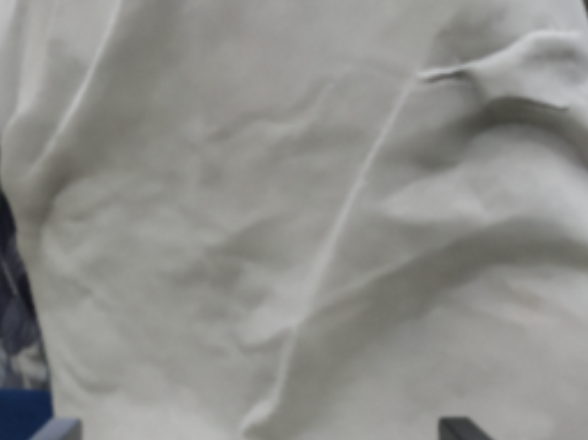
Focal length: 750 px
- Estimate the depth separation of the spot at pixel (169, 372) relative to the spot at pixel (561, 86). Report lengths in cm.
- 15.5 cm.
- If I drew a straight line from the spot at pixel (508, 245) to the spot at pixel (169, 372), how long would it be? Report lengths in cm.
- 23.1 cm.
- Let me check the distance from the spot at pixel (561, 86) to the spot at pixel (270, 14). Report lengths in cm.
- 13.3 cm.
